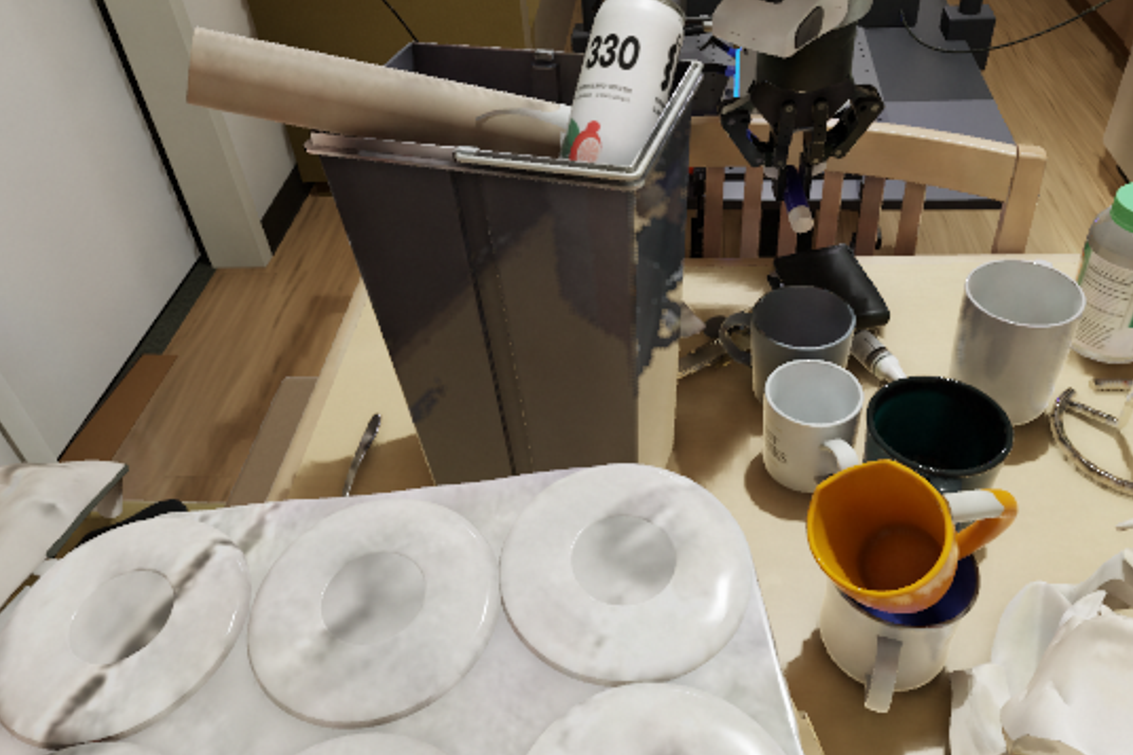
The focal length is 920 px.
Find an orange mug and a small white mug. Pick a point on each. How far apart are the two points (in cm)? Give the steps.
Orange mug: pixel (871, 553), depth ≈ 64.0 cm
Small white mug: pixel (810, 415), depth ≈ 80.5 cm
Gap across the image ≈ 7.8 cm
Depth gap = 80.5 − 64.0 = 16.5 cm
Total distance = √(gap across the image² + depth gap²) = √(7.8² + 16.5²) = 18.3 cm
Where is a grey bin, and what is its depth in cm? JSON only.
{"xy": [571, 269], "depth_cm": 57.2}
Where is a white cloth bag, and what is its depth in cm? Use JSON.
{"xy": [1038, 684], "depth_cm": 54.6}
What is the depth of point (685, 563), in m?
0.38
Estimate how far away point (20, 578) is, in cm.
100.1
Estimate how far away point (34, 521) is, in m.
1.05
